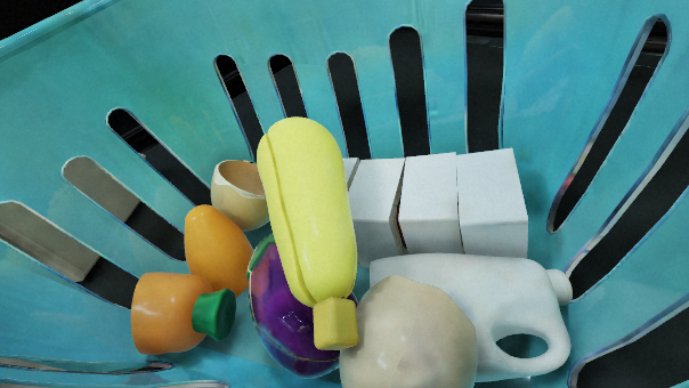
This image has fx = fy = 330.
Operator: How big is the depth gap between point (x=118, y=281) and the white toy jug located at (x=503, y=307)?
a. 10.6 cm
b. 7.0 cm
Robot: a. 10.6 cm
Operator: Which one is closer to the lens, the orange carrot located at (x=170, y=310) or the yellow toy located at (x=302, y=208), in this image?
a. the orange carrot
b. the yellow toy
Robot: b. the yellow toy
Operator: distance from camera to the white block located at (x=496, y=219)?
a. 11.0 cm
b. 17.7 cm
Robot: a. 11.0 cm
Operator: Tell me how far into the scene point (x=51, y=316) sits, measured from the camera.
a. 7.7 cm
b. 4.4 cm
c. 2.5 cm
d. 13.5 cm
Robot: d. 13.5 cm
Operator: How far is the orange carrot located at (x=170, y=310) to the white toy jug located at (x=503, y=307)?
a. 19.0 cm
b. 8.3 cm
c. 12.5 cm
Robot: c. 12.5 cm
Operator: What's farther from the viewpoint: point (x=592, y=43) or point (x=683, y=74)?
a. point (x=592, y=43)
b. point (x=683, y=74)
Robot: a. point (x=592, y=43)
